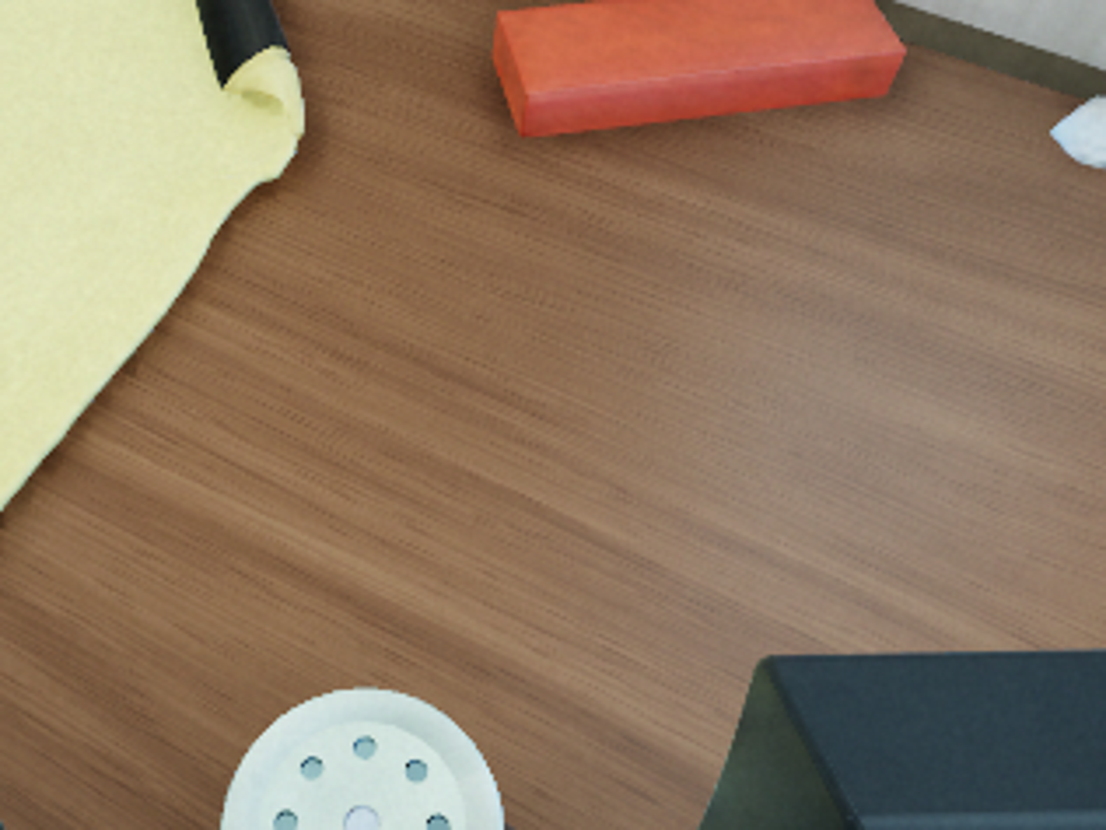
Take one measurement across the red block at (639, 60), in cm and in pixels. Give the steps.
Real size ~ 9.0 cm
Endpoints: (497, 76), (895, 32)
Size in the image = sqrt((895 - 497)**2 + (76 - 32)**2) = 400 px
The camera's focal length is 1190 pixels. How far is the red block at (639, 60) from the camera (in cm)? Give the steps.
Depth = focal length * real size / size in the image = 1190 * 9.0 / 400 = 26.8 cm
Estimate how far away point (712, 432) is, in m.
0.22
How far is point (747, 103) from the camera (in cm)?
26.7
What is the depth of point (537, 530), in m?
0.20
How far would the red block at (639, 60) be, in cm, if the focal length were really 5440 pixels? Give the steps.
Depth = focal length * real size / size in the image = 5440 * 9.0 / 400 = 122.4 cm
